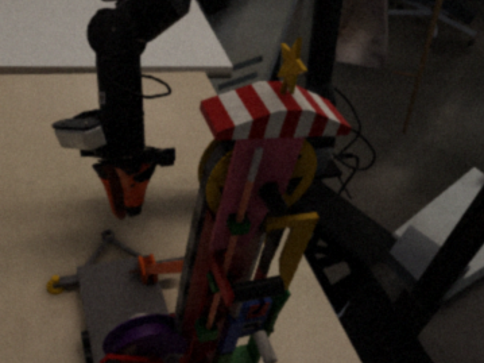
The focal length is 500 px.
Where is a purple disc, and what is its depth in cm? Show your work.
Pixel: (150, 333)
Endpoints: (104, 339), (184, 339)
Span in pixels = 184 - 104 = 80 px
Physical span ≈ 7.1 cm
Depth = focal length · physical span / span in pixels = 500 · 7.1 / 80 = 44.4 cm
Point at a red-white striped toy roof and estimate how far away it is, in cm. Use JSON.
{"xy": [268, 108], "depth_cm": 28.8}
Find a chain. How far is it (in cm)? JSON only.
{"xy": [184, 282], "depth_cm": 40.2}
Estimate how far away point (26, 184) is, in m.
0.775
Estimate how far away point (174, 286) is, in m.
0.683
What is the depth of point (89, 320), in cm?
60.3
